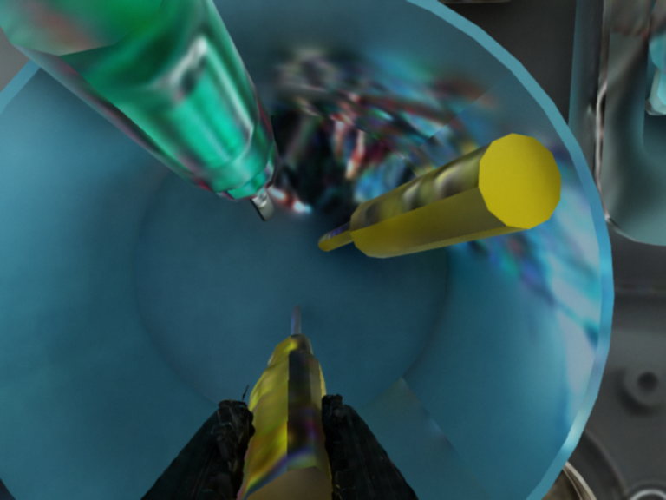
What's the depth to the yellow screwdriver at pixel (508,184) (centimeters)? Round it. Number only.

10

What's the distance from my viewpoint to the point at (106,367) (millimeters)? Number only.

161

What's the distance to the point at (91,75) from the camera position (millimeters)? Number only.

76

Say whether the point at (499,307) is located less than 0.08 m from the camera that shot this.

No

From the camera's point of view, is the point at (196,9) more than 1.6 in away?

Yes

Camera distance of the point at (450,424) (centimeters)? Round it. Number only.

15

